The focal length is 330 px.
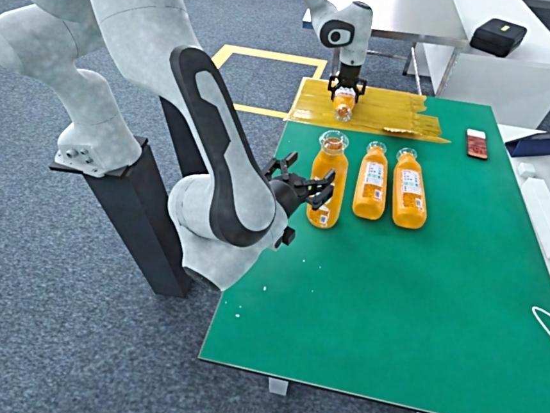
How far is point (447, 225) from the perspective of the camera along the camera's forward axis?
0.905 meters

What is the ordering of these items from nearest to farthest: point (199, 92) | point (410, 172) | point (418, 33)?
point (199, 92) < point (410, 172) < point (418, 33)

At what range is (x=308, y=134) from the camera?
117.0cm

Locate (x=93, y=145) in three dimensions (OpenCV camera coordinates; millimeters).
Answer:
(-457, -156, 867)

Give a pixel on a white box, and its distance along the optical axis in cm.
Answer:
(540, 197), 91.6 cm

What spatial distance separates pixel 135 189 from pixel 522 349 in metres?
1.052

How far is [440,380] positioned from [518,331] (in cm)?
23.5

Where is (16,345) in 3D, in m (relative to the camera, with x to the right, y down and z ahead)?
(-1.027, 0.559, 1.394)

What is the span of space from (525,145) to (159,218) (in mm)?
1292

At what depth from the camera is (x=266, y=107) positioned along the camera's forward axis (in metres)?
2.519

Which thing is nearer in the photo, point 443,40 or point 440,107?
point 440,107

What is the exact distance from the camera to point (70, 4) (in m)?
0.594

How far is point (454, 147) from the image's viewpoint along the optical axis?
1130mm

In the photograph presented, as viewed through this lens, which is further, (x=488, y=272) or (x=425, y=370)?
(x=488, y=272)

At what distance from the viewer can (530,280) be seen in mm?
790

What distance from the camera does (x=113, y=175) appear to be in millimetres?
913

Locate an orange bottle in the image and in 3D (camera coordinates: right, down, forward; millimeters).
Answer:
[371,189], at (275, -48, 903)

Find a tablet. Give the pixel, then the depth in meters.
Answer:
[536, 147], 1.089 meters

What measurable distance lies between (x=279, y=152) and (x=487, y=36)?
1.350 meters

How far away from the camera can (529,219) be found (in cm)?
92.0
